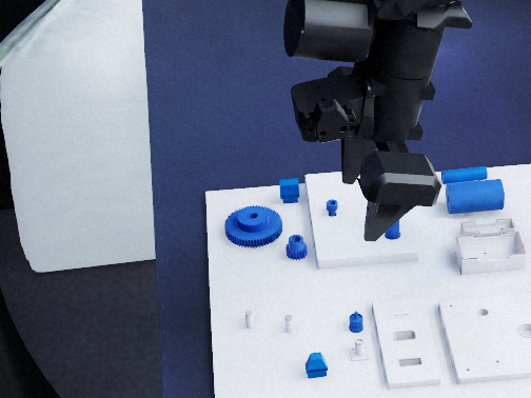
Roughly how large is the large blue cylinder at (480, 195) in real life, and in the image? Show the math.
True span ≈ 6.2 cm
Opposite edges: (445, 199), (504, 193)
Apparent span = √((504 - 445)² + (199 - 193)²) = 59 px
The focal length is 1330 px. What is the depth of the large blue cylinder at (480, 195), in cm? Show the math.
Depth = focal length × true span / apparent span = 1330 × 6.2 / 59 = 139.8 cm
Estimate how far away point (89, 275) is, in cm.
272.0
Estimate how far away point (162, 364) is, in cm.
128.1
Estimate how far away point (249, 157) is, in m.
1.544
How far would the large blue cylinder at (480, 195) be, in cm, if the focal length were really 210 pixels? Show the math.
Depth = focal length × true span / apparent span = 210 × 6.2 / 59 = 22.1 cm
